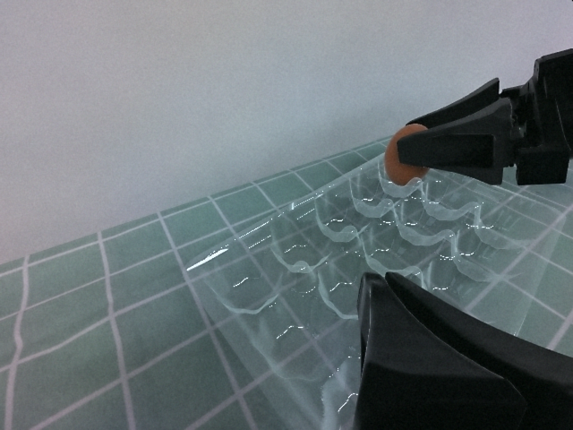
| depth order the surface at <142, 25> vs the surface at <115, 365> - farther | The surface at <142, 25>. |
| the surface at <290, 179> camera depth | 273 mm. |
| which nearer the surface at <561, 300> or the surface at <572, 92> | The surface at <572, 92>. |
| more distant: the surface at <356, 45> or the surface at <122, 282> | The surface at <356, 45>. |
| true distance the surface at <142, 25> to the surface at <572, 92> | 259 mm. |
